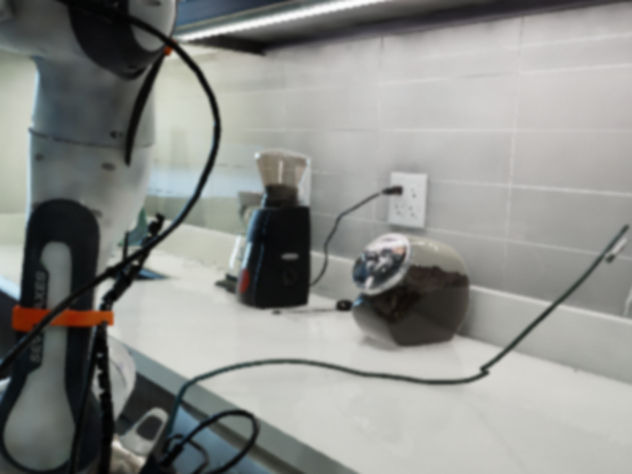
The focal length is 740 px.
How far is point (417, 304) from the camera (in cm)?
135.6
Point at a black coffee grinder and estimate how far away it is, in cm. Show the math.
Position in the image: (281, 268)
Edge pixels: (271, 309), (279, 154)
Span in pixels = √((279 - 271)² + (309 - 154)²) = 155 px
Physical span ≈ 34.2 cm
Distance = focal length × physical span / span in pixels = 740 × 34.2 / 155 = 163.3 cm
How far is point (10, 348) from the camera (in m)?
1.93
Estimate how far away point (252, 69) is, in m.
2.06
